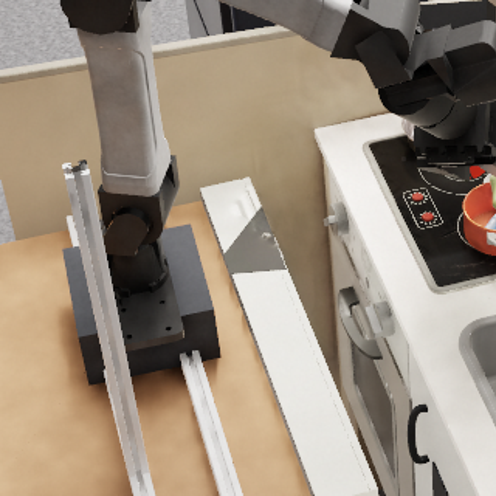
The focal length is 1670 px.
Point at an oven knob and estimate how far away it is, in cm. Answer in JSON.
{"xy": [375, 318], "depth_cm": 178.4}
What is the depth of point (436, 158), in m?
1.608
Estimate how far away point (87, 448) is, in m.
1.674
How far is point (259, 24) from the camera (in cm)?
222.9
